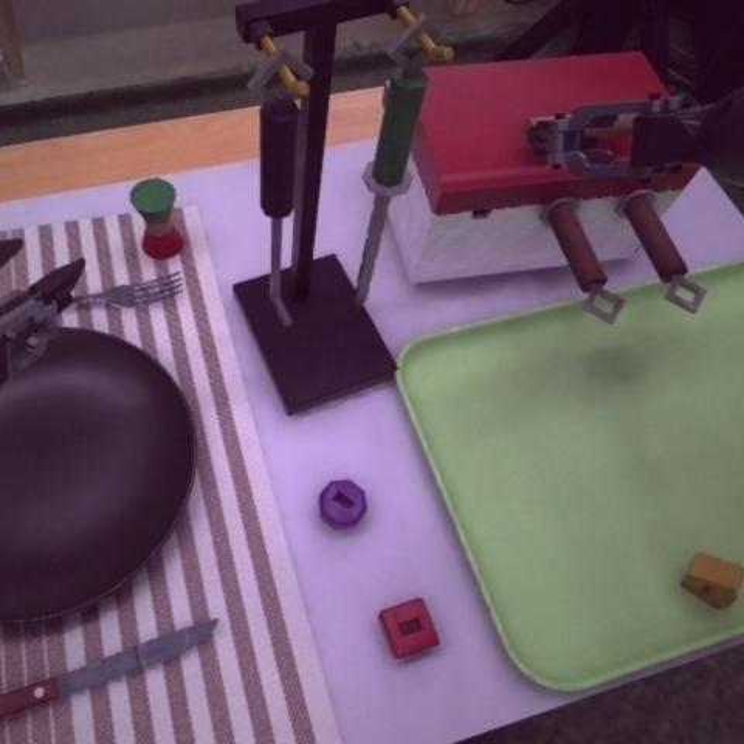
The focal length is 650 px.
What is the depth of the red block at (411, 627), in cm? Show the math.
Physical size ≈ 3.2 cm
Opposite edges: (384, 637), (431, 620)
Size in the image = sqrt((431 - 384)^2 + (637 - 620)^2) = 50 px
Distance from the camera = focal length * physical size / size in the image = 650 * 3.2 / 50 = 41.6 cm
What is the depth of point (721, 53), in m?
1.507
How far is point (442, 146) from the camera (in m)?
0.462
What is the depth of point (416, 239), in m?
0.518
